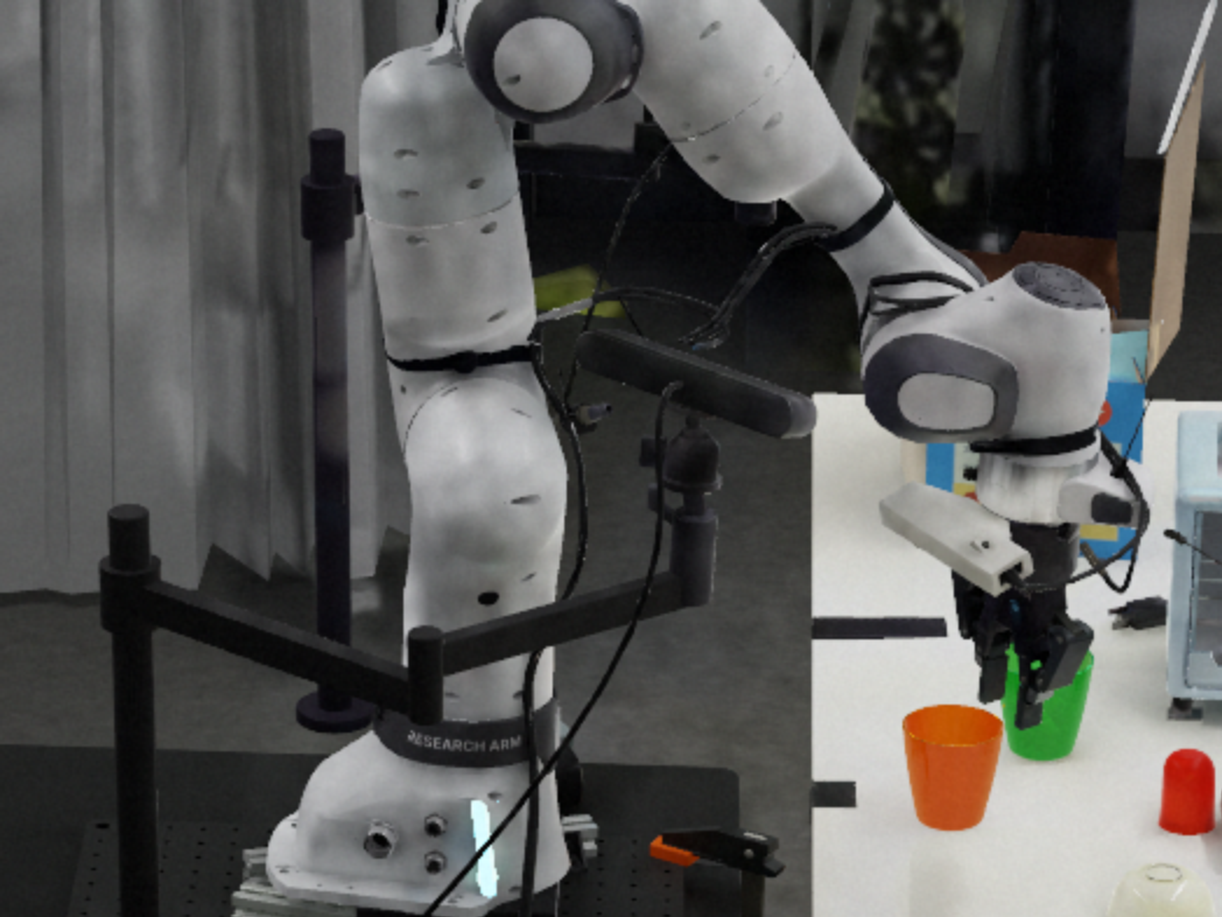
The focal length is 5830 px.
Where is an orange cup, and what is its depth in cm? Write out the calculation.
Position in the image: (943, 766)
Endpoints: (953, 704), (953, 830)
Size in the image = 830 - 704 = 126 px
Physical size ~ 10.1 cm
Distance = focal length * physical size / size in the image = 5830 * 10.1 / 126 = 467.3 cm
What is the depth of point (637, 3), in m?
4.04
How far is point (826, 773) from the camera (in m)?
4.57
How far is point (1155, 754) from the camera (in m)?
4.62
